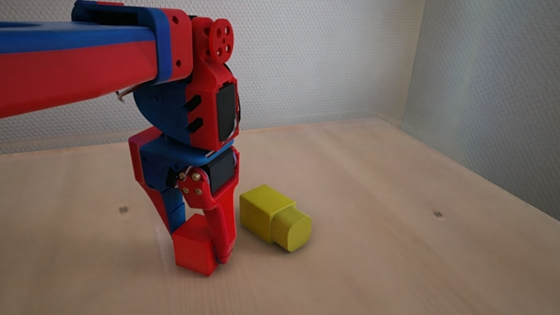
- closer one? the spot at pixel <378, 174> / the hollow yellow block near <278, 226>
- the hollow yellow block near <278, 226>
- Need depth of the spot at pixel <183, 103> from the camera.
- 211 millimeters
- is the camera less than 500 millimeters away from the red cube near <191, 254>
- yep
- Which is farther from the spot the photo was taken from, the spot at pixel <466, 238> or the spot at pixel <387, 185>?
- the spot at pixel <387, 185>
